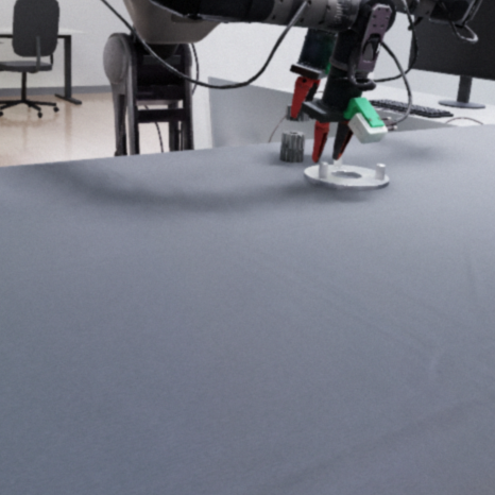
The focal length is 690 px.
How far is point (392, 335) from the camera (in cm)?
60.6
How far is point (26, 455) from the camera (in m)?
0.428
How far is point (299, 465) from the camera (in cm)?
43.0
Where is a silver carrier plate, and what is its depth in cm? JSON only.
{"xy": [362, 182], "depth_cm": 108.7}
